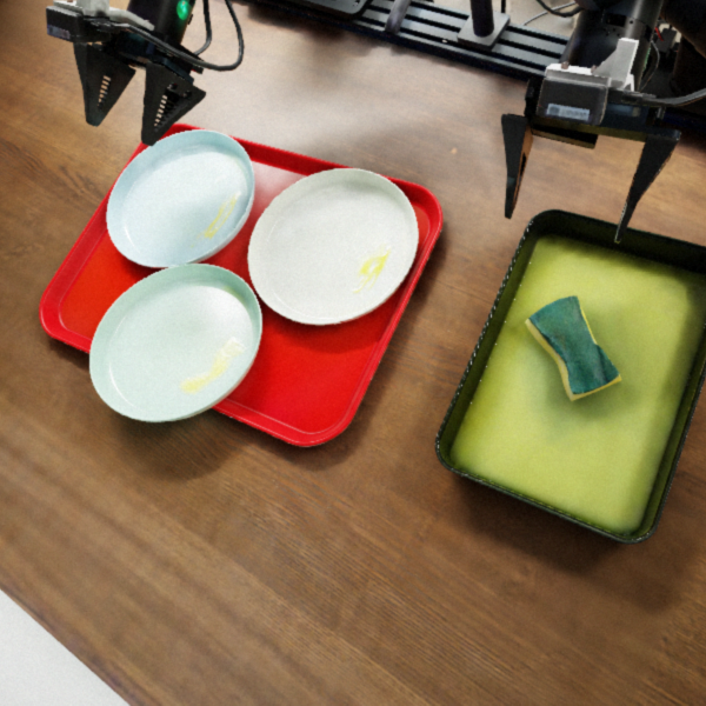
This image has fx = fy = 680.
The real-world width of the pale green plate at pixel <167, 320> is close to 18.6 centimetres.
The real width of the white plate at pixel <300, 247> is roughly 18.3 centimetres.
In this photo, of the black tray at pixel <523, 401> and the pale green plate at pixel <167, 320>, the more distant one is the pale green plate.
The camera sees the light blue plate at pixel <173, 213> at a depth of 79.7 centimetres.
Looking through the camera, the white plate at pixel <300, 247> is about 73.7 centimetres away.
